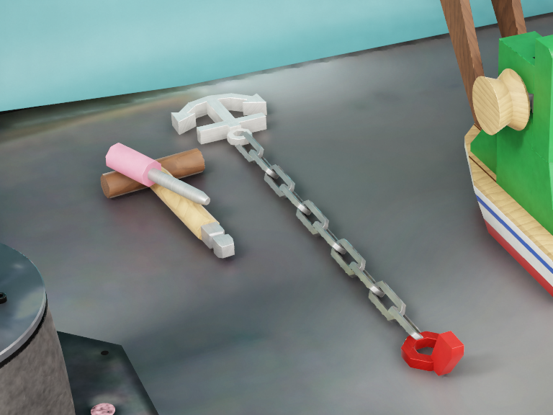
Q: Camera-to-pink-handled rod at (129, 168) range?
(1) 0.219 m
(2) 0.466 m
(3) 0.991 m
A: 3
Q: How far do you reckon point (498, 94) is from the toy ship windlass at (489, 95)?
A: 0.008 m
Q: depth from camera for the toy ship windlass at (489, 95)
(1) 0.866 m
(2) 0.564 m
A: 1
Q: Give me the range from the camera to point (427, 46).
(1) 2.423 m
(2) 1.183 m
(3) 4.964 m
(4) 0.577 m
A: 2
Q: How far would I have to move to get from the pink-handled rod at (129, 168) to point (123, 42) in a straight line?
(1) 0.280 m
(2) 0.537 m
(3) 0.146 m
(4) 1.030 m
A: 3
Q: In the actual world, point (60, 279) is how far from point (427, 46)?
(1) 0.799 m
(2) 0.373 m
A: 2
